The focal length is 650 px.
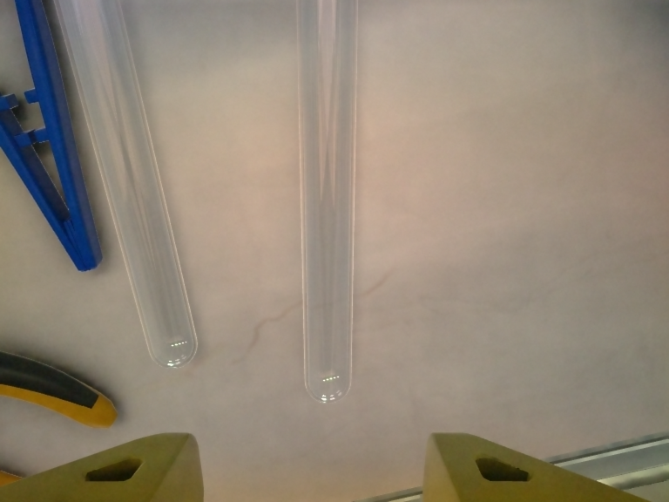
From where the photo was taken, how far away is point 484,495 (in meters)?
0.065

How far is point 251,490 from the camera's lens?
0.676 feet

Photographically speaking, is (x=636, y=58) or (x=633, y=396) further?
(x=633, y=396)

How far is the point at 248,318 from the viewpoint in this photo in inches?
7.18

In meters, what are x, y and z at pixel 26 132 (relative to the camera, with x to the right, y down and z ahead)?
(-0.073, -0.028, 0.156)

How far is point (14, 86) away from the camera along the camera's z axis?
157mm

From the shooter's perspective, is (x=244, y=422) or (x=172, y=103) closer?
(x=172, y=103)

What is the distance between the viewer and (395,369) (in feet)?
0.620

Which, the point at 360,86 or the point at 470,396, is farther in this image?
the point at 470,396

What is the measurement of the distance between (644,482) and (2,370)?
212mm

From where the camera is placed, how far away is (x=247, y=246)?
17.4cm

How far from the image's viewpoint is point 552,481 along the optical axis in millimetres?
67

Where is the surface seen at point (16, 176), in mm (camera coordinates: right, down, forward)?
(-81, -19, 166)

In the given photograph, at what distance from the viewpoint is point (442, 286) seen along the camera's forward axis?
0.586 ft

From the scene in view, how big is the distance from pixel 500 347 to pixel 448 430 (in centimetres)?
3.2

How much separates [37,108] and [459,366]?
0.430 ft

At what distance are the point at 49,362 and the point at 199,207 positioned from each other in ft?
0.216
